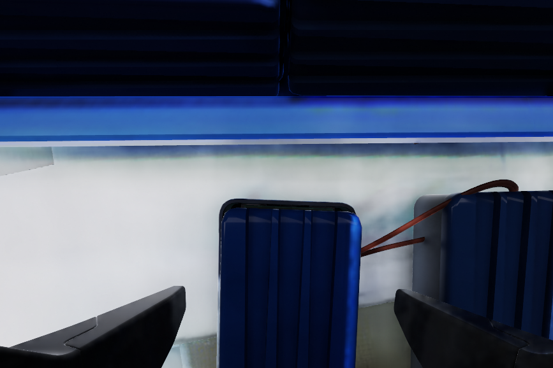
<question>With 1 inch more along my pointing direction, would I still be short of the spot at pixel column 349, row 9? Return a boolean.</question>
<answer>False</answer>
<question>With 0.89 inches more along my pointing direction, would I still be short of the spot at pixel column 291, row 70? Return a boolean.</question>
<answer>True</answer>
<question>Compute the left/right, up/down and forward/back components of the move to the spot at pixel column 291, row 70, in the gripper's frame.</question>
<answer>Go 0.1 inches to the right, 3.9 inches up and 1.6 inches forward.</answer>
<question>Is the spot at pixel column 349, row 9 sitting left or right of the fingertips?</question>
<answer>Right, judging by the image.</answer>
